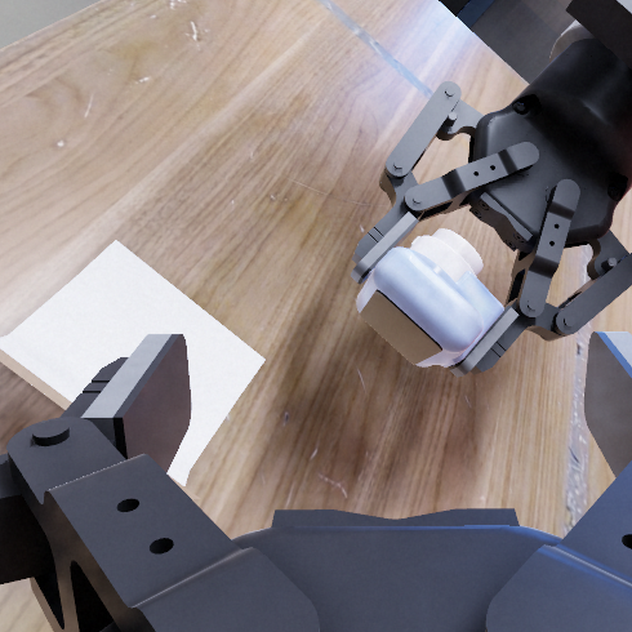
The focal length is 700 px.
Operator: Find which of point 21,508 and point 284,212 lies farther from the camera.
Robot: Point 284,212 is farther.
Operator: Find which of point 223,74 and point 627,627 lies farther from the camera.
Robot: Point 223,74 is farther.
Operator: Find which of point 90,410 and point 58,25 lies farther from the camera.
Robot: Point 58,25 is farther.
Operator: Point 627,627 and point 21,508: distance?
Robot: Approximately 3.2 in.
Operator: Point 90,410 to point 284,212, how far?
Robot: Estimated: 14.3 in.
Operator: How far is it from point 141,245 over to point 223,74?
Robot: 7.3 in
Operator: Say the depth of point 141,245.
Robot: 15.5 in or so.
